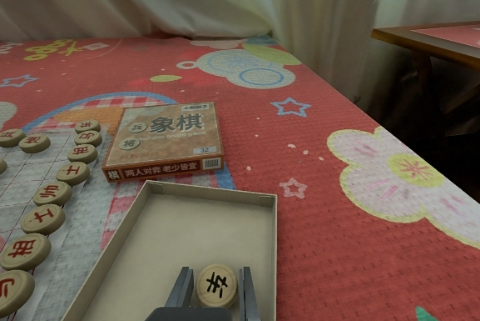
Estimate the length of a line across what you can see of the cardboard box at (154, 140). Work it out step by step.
Real size ~ 12.2 cm
Edge pixels: (109, 146), (220, 133)
Size in the image = sqrt((220 - 109)**2 + (146 - 133)**2) = 112 px
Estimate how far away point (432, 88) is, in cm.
83.7
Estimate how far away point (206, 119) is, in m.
0.273
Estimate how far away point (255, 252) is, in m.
0.167
